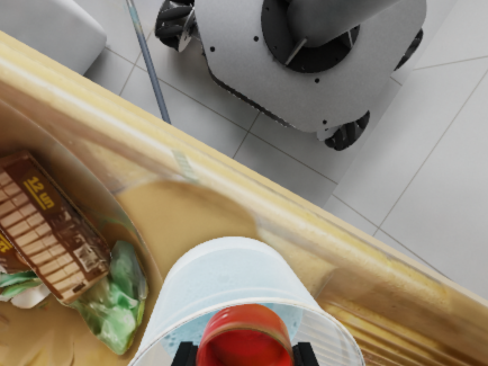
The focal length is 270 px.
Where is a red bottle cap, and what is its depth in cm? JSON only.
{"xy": [254, 353], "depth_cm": 15.3}
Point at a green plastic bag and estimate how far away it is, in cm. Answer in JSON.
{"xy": [102, 302], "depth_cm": 29.9}
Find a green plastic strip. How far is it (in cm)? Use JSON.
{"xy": [30, 284], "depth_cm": 33.5}
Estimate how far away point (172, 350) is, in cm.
17.3
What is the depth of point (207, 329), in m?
0.139
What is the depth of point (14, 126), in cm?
26.6
